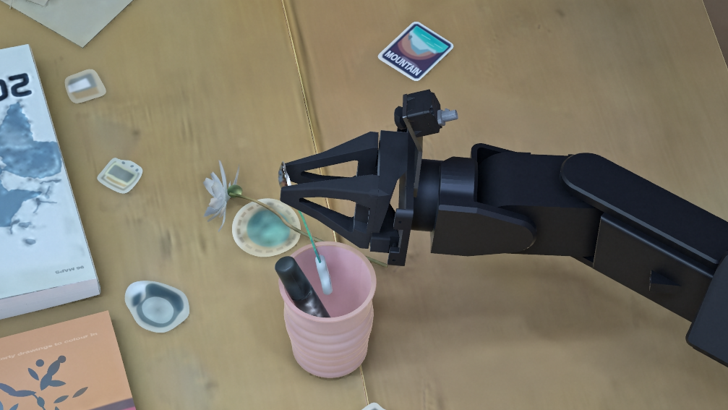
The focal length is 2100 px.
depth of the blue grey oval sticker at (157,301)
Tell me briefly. Roughly 182 cm from the viewpoint.
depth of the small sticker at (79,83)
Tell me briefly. Roughly 197 cm from the viewpoint.
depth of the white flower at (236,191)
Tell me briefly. Roughly 187 cm from the viewpoint.
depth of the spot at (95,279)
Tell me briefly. Roughly 180 cm from the viewpoint.
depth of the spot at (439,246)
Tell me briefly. Roughly 164 cm from the viewpoint.
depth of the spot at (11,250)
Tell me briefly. Roughly 182 cm from the viewpoint.
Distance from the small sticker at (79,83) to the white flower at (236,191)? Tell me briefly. Best guess: 21 cm.
